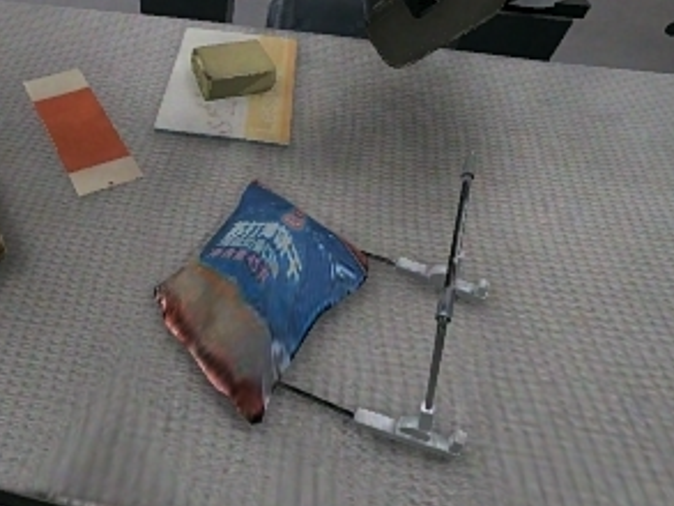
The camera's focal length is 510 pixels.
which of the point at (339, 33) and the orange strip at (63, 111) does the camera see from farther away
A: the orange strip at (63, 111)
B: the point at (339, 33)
B
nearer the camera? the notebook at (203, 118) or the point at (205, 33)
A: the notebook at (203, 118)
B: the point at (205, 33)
A
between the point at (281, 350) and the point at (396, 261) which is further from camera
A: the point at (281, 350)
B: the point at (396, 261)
B
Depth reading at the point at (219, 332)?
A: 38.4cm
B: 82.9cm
A
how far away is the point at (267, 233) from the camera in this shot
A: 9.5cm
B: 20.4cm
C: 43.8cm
C
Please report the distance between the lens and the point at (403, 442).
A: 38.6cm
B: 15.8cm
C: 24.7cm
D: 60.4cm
A
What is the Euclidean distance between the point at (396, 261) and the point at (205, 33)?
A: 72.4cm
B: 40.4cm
B
